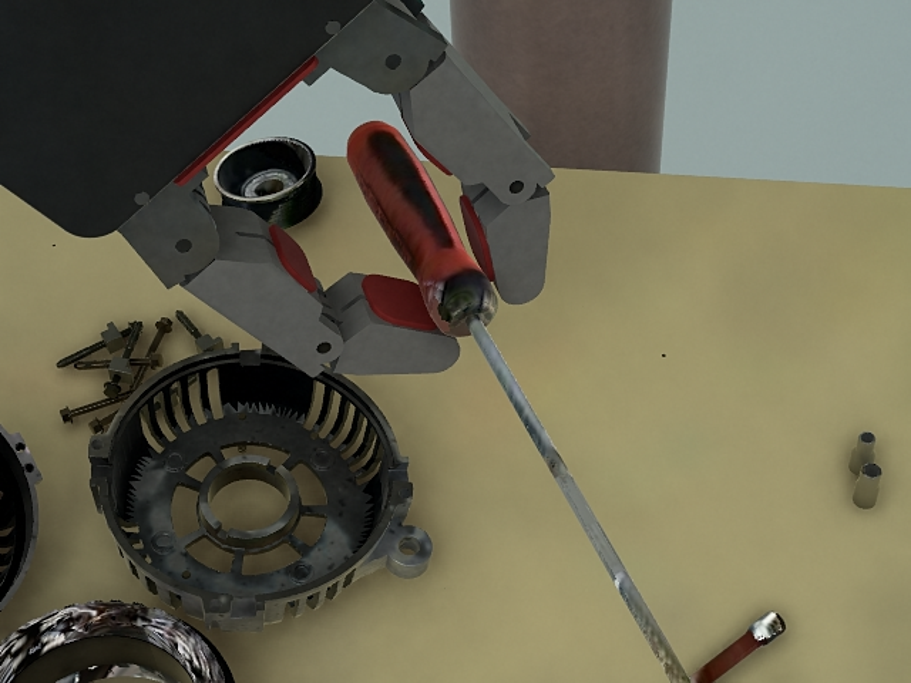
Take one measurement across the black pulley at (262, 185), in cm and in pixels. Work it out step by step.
Real size: about 5.6 cm
Endpoints: (220, 195), (315, 174)
Size in the image = sqrt((315 - 220)^2 + (195 - 174)^2) = 97 px
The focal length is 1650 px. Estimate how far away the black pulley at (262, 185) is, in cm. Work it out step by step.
Distance from the camera = focal length * real size / size in the image = 1650 * 5.6 / 97 = 95.3 cm
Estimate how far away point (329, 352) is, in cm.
64.2
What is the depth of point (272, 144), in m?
0.988
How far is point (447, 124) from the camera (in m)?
0.591
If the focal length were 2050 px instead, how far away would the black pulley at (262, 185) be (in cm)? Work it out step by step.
Distance from the camera = focal length * real size / size in the image = 2050 * 5.6 / 97 = 118.4 cm
